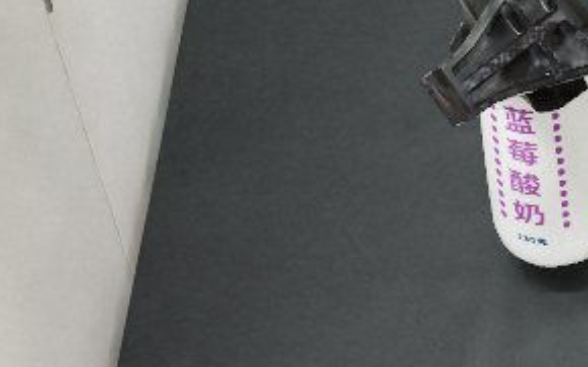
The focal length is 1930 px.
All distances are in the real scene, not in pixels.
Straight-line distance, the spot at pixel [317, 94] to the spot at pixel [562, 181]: 21.0cm.
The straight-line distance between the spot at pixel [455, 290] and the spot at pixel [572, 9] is 22.0cm.
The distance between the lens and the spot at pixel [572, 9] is 65.0cm.
